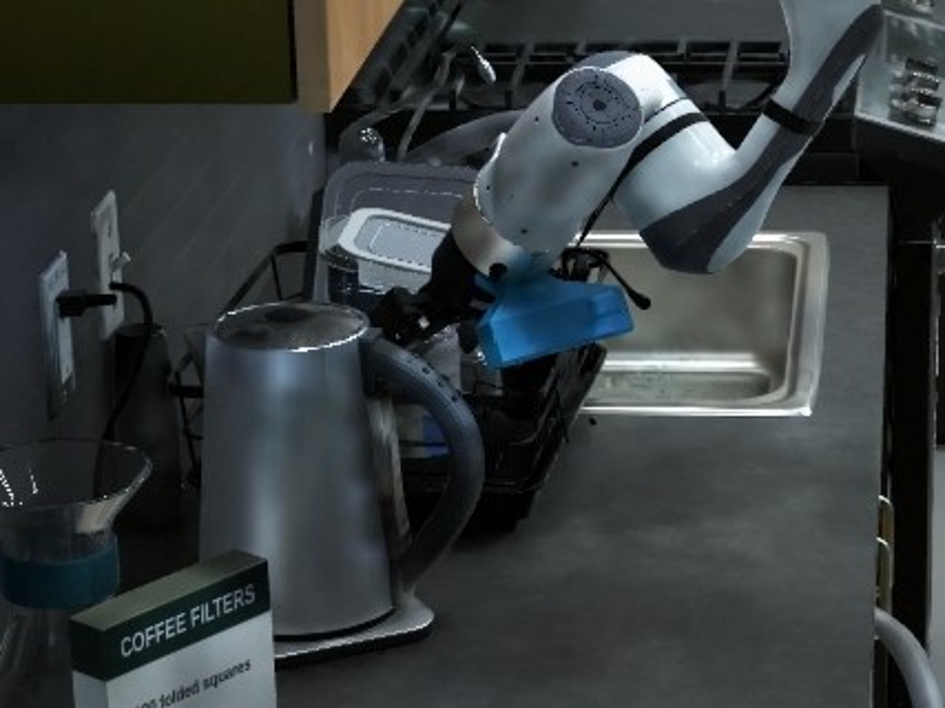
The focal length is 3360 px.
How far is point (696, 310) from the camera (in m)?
3.456
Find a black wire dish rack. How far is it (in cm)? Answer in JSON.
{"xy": [503, 401], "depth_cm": 262.4}
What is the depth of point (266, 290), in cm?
332.4
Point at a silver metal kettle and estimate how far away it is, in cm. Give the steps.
Position in the image: (257, 366)
Edges: (326, 301), (351, 634)
Apparent span = √((351 - 326)² + (634 - 301)²) = 334 px
Physical span ≈ 24.5 cm
Depth = focal length × physical span / apparent span = 3360 × 24.5 / 334 = 246.5 cm
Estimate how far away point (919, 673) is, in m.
2.609
